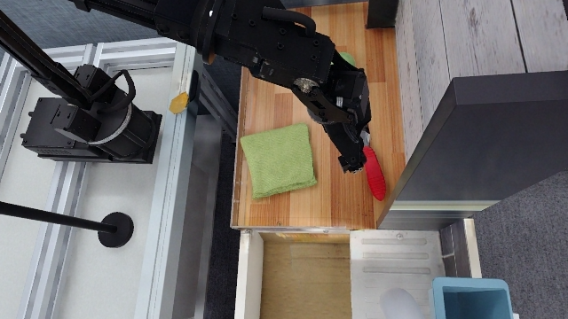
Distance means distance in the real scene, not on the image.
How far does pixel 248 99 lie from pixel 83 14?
426 millimetres

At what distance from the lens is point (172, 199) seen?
1.756ft

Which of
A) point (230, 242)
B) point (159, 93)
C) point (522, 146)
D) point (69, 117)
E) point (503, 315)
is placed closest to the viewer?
point (522, 146)

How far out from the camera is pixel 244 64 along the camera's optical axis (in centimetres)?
25.6

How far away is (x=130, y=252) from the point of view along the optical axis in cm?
56.2

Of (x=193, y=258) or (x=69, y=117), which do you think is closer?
(x=69, y=117)

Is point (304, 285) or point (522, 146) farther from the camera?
point (304, 285)

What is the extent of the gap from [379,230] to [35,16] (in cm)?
80.0

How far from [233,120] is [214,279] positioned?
478mm

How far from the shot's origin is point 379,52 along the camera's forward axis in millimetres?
550

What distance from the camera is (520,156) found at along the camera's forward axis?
178 millimetres

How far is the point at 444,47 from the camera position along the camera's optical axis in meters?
0.292

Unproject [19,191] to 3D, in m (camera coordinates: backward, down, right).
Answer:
(-0.640, 0.061, -0.501)

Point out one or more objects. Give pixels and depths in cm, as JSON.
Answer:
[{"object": "green napkin", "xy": [292, 155], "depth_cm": 51.1}]

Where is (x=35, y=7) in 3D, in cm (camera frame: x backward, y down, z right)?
(-68.3, -30.8, -50.4)

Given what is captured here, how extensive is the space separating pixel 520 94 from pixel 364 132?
15.15 inches

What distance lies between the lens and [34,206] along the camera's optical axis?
62.3cm

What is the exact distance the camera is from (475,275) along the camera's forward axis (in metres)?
0.340
